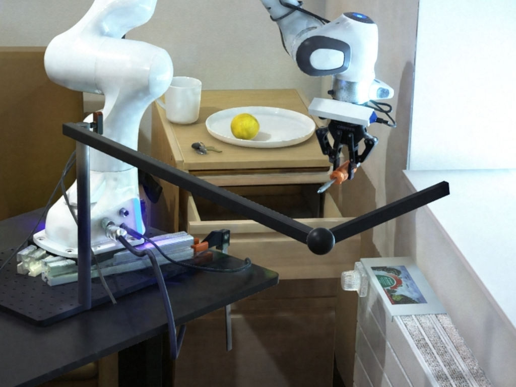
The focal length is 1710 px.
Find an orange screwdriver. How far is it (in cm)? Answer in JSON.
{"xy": [334, 178], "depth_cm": 359.6}
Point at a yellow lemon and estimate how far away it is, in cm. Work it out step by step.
Pixel: (239, 129)
Edge pixels: (234, 116), (254, 137)
Span in the image = sqrt((254 - 234)**2 + (137 - 116)**2) = 29 px
Physical span ~ 6.7 cm
Depth = focal length * physical span / span in the image = 1710 * 6.7 / 29 = 395.1 cm
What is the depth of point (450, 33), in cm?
367.9
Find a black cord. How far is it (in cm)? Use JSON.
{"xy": [215, 270], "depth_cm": 323.0}
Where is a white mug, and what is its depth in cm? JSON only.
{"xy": [185, 100], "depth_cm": 412.9}
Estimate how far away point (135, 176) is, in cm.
327.3
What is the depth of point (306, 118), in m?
4.185
